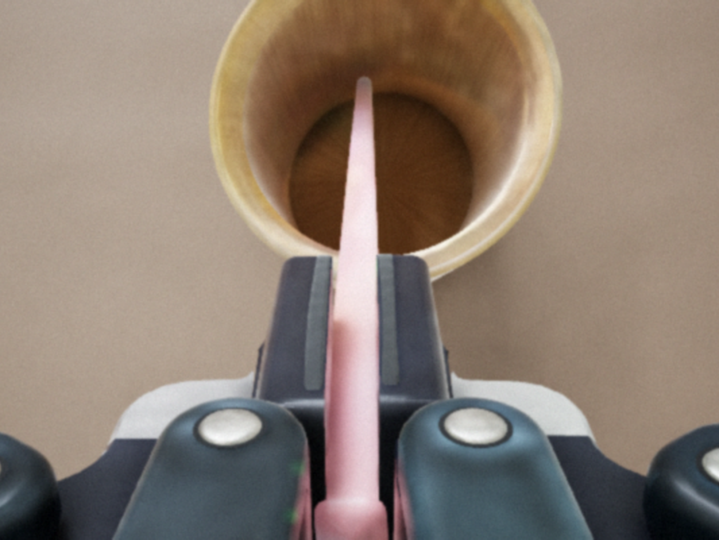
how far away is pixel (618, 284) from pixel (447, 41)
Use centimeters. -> 13.0 centimeters
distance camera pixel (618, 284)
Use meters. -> 0.324 meters
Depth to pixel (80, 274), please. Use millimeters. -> 327 millimeters
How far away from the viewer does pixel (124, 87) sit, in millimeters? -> 331 millimeters
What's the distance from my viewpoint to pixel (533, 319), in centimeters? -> 32.4 centimeters
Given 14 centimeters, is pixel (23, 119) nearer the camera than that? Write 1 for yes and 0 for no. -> 0
